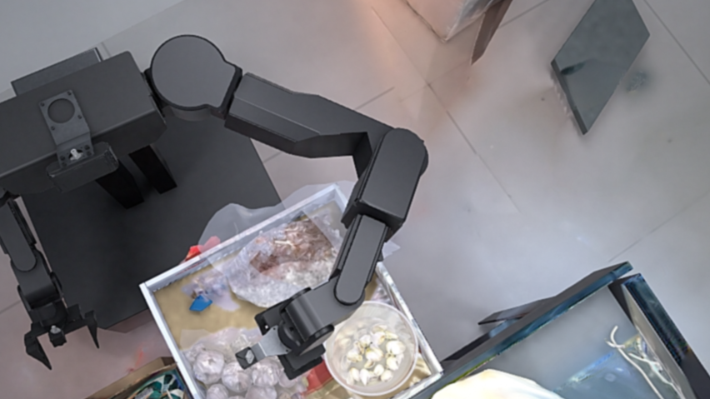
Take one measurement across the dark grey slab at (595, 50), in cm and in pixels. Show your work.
Real span ≈ 21.5 cm
Opposite edges: (570, 34), (627, 70)
Apparent span = √((627 − 570)² + (70 − 34)²) = 67 px
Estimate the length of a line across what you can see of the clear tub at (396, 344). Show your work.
Real span ≈ 16.6 cm
Opposite edges: (337, 382), (409, 321)
Apparent span = √((409 − 337)² + (382 − 321)²) = 94 px
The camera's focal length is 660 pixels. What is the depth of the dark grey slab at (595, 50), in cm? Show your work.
Depth = focal length × real span ÷ apparent span = 660 × 21.5 ÷ 67 = 211.8 cm
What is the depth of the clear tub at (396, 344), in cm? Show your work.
Depth = focal length × real span ÷ apparent span = 660 × 16.6 ÷ 94 = 116.6 cm
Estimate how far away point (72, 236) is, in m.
1.707
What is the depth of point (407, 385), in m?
1.265
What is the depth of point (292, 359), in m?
1.027
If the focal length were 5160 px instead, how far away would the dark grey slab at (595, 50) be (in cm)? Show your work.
Depth = focal length × real span ÷ apparent span = 5160 × 21.5 ÷ 67 = 1655.8 cm
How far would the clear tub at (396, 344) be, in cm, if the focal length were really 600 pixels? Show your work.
Depth = focal length × real span ÷ apparent span = 600 × 16.6 ÷ 94 = 106.0 cm
